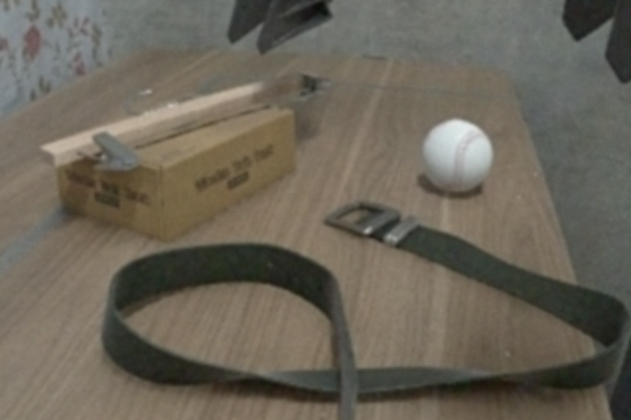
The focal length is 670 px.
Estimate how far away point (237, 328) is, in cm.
45.2
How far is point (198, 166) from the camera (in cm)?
56.9
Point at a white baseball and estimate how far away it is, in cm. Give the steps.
Position in the image: (456, 146)
Opposite edges: (431, 132), (480, 181)
Size in the image = √((480 - 431)² + (181 - 132)²) = 69 px
Real size ≈ 6.8 cm
Distance from the camera = focal length × real size / size in the image = 670 × 6.8 / 69 = 66.0 cm
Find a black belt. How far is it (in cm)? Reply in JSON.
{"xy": [590, 312], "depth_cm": 44.5}
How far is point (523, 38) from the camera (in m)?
1.160
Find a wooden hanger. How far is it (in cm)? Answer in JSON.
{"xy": [156, 119], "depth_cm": 60.9}
